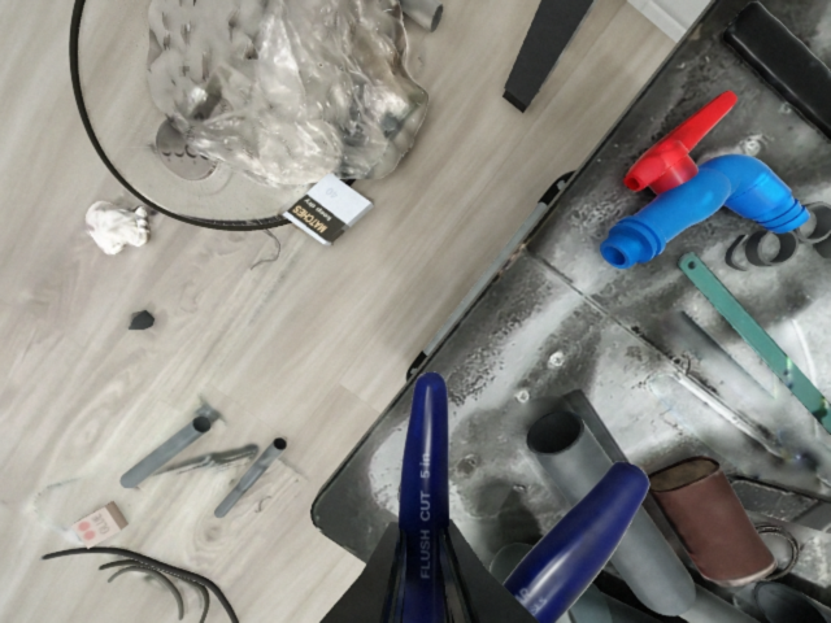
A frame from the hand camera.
Q1. The reddish brown sanding block at 690,508 less wide than 3 centimetres?
A1. no

Q2. Which one is more distant from the lens: the small pink box at 111,525 or the green saw blade at 755,342?
A2. the small pink box

Q3. How much distance separates the camera from the reddish brown sanding block at 690,508? Don't use digits.
A3. sixteen centimetres

Q4. Quick one: depth of the blue handled cutters at 588,519? Don't use digits.
A4. nine centimetres

